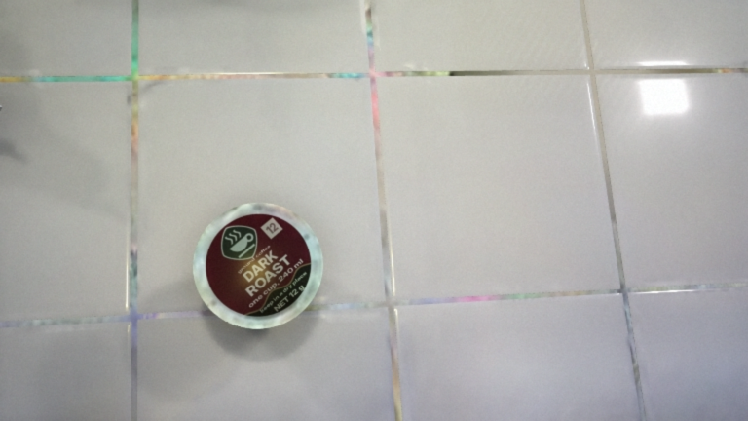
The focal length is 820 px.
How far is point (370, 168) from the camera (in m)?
0.386
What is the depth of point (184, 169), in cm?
37.5
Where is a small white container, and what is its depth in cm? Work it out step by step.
Position in the image: (266, 285)
Edge pixels: (192, 266), (323, 266)
Apparent size = 323 − 192 = 131 px
Real size ≈ 5.0 cm
Depth = focal length × real size / apparent size = 820 × 5.0 / 131 = 31.3 cm
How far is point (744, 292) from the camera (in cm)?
39.4
